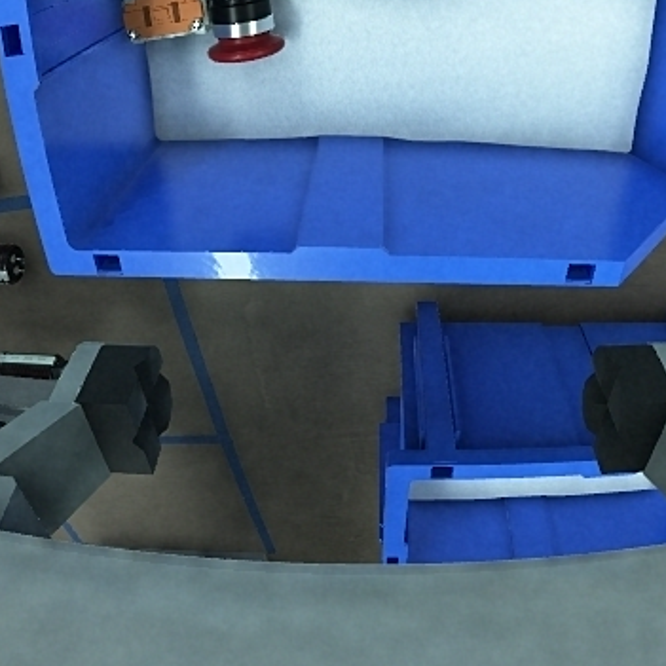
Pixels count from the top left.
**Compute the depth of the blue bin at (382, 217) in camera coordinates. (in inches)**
9.7 inches.

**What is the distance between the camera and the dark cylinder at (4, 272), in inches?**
15.3 inches.

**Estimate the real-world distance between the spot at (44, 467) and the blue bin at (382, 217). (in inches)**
7.2 inches.

